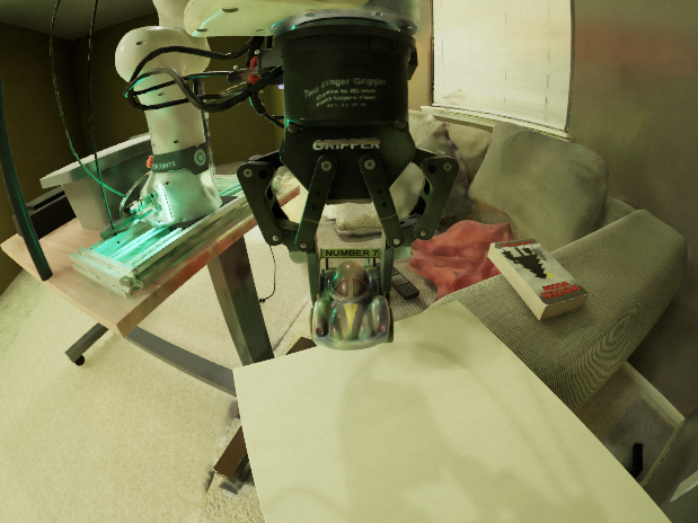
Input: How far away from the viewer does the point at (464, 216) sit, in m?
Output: 1.223
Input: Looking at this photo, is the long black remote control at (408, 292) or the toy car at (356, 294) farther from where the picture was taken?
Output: long black remote control
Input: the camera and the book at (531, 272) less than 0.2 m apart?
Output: Nope.
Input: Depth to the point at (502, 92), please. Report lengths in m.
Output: 1.403
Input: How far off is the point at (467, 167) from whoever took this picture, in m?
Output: 1.196
